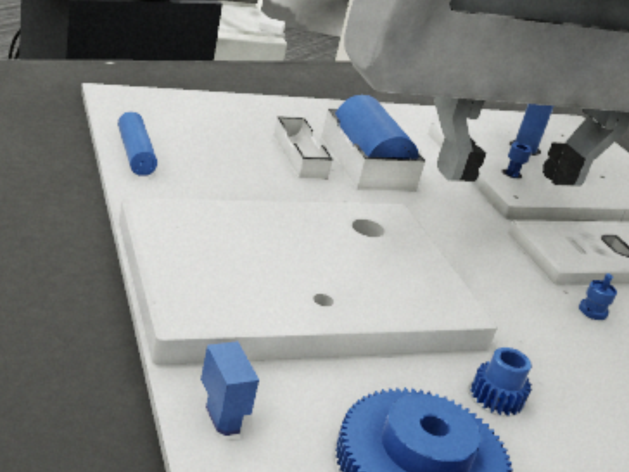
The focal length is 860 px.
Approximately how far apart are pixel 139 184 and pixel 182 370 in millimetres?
146

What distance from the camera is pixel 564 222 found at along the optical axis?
0.492 metres

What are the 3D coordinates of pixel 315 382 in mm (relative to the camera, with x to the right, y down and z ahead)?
(0, 58, 342)

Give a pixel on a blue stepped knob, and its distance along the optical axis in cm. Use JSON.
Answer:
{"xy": [602, 299], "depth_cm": 42.1}

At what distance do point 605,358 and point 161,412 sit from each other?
209mm

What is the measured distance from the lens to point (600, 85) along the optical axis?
0.403 metres

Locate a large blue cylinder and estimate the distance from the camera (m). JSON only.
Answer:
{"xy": [370, 132], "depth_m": 0.495}

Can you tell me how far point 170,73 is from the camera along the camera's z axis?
0.601 m

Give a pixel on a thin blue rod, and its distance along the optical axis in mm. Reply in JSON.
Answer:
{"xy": [133, 144], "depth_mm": 454}

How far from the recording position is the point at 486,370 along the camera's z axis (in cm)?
35.4

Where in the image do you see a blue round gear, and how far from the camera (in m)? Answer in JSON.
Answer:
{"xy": [394, 450], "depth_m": 0.298}

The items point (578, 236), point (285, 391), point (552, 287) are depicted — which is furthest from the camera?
point (578, 236)

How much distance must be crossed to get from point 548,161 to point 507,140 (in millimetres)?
132

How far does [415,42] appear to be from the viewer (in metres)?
0.361

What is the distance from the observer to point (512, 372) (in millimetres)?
342

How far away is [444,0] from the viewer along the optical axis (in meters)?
0.356

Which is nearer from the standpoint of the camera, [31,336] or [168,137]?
[31,336]

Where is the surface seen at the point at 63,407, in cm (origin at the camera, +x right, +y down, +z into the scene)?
(-9.1, 6.2, 31.0)

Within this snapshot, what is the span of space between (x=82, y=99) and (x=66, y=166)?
0.298 ft

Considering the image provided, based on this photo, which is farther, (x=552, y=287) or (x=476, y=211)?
(x=476, y=211)

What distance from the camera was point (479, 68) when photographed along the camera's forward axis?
37.8 cm
